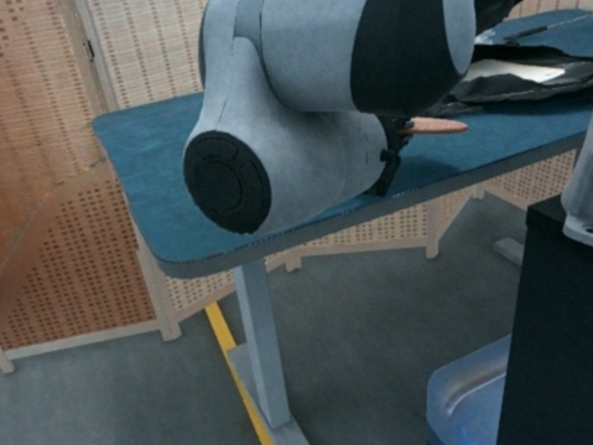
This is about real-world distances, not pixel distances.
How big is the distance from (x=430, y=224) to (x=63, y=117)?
1.174m

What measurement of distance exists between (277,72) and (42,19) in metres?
1.043

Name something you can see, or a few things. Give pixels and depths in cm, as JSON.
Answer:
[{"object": "round brown woven placemat", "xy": [425, 128], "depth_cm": 59.0}]

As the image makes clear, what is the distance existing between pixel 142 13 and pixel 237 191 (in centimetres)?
108.2

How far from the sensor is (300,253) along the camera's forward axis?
1.812 metres

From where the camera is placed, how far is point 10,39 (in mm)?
1132

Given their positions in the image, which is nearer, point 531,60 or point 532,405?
point 532,405

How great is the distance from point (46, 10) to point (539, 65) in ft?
3.477

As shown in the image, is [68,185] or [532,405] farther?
[68,185]

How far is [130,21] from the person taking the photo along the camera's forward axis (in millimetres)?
1212

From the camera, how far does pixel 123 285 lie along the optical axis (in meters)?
1.462

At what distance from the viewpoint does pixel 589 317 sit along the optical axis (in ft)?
1.783

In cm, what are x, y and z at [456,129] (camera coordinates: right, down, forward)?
(18.5, -10.8, 60.0)

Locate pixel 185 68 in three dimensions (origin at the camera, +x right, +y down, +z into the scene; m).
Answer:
(-0.292, -0.401, 1.335)

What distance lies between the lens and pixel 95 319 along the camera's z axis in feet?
4.910

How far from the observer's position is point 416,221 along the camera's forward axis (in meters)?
1.747

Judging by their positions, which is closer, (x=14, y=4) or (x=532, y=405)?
(x=532, y=405)

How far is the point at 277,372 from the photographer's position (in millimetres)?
1147
